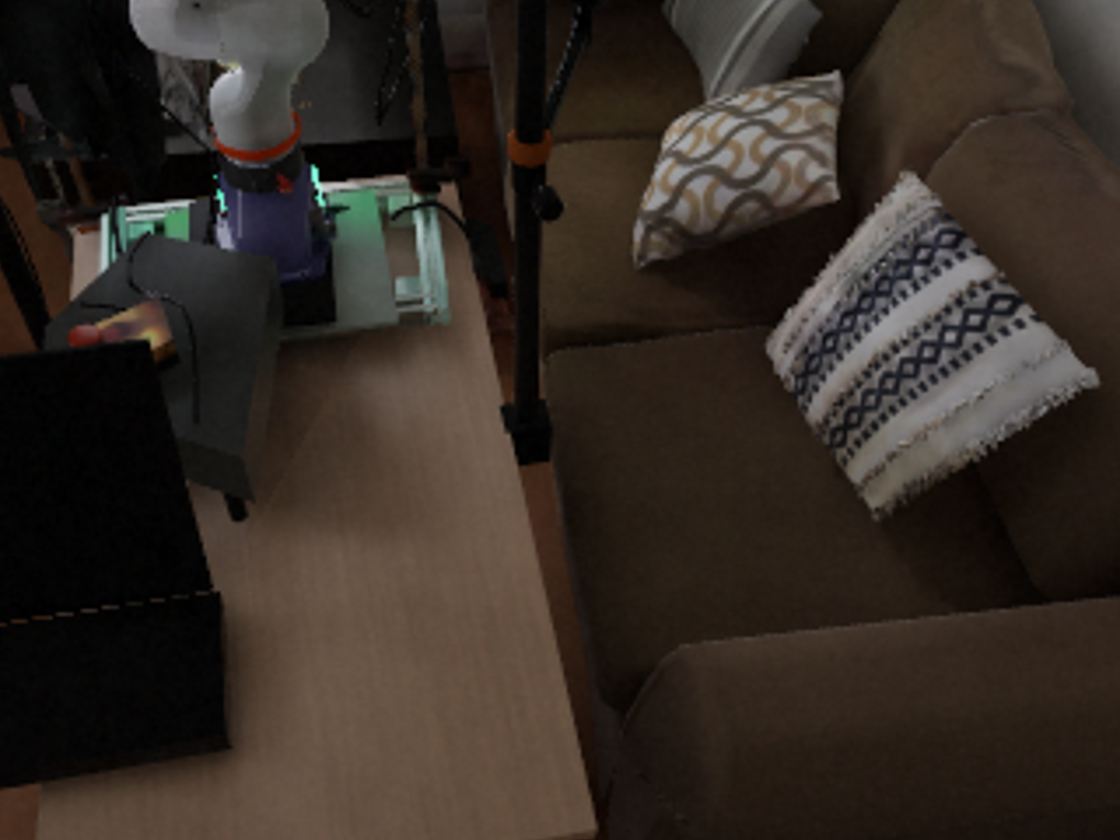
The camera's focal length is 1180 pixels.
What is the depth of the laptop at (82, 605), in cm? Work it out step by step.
Actual size ≈ 46.0 cm
Endpoints: (15, 353), (124, 759)
Apparent size = √((124 - 15)² + (759 - 353)²) = 420 px
Depth = focal length · actual size / apparent size = 1180 · 46.0 / 420 = 129.2 cm
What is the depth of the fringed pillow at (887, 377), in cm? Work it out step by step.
Actual size ≈ 39.0 cm
Endpoints: (817, 440), (1004, 273)
Apparent size = √((1004 - 817)² + (440 - 273)²) = 251 px
Depth = focal length · actual size / apparent size = 1180 · 39.0 / 251 = 183.3 cm
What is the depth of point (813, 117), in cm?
214.5
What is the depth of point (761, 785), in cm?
144.7
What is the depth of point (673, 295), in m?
2.246
